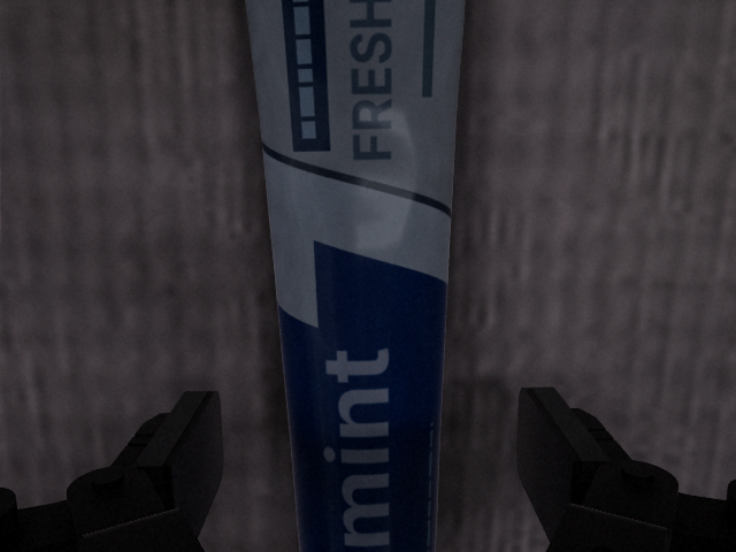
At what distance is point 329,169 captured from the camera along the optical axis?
13.4 centimetres

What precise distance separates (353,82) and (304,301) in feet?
0.150

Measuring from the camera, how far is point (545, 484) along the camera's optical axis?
129 millimetres

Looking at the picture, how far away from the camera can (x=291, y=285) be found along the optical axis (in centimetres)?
13.9

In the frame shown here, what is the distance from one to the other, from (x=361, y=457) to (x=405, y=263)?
0.042m

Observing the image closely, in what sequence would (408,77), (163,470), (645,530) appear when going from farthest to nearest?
(408,77) > (163,470) > (645,530)

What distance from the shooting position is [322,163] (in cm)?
13.4

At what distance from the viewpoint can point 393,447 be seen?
14.0 cm

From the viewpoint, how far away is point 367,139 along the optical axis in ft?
0.435

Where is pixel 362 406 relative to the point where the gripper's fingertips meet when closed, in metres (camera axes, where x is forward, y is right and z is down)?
(-0.012, -0.002, -0.007)

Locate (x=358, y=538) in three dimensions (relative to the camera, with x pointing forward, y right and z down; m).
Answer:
(0.142, -0.002, 0.056)

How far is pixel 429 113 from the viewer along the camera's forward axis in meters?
0.134

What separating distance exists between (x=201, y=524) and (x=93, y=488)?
35mm

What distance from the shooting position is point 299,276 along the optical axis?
13.8 cm

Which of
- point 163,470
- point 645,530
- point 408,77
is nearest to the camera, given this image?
point 645,530

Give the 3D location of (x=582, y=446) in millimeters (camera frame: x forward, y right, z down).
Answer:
(117, 38, 30)

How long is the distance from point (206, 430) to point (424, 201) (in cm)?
6.5

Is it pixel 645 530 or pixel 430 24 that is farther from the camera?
pixel 430 24

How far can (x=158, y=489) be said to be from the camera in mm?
112

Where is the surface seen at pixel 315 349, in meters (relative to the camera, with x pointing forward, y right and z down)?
(0.138, -0.011, 0.015)

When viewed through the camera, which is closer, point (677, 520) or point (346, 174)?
point (677, 520)

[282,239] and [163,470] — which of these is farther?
[282,239]

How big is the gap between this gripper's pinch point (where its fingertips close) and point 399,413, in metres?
0.014

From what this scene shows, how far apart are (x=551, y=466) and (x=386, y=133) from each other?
7.2 cm

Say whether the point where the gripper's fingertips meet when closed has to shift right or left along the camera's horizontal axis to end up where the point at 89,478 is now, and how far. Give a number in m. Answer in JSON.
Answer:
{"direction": "left", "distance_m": 0.045}
